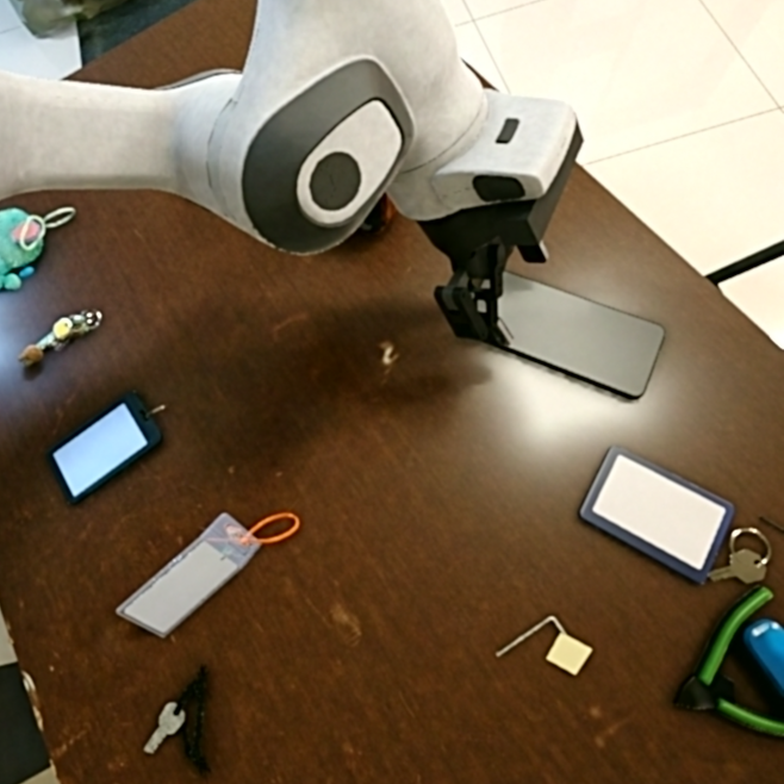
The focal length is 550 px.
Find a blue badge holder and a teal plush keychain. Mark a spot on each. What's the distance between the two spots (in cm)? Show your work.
Blue badge holder: pixel (642, 516), depth ~ 46.8 cm
Teal plush keychain: pixel (22, 241), depth ~ 61.1 cm
Difference across the image ~ 65.8 cm
Depth difference = 61.1 - 46.8 = 14.3 cm
Total distance = sqrt(difference across the image**2 + depth difference**2) = sqrt(65.8**2 + 14.3**2) = 67.3 cm
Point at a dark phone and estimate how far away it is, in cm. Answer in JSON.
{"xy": [580, 330], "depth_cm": 52.6}
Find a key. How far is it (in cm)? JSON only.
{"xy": [172, 714], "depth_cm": 46.3}
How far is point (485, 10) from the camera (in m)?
1.686
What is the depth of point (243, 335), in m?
0.586
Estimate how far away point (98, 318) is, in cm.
61.8
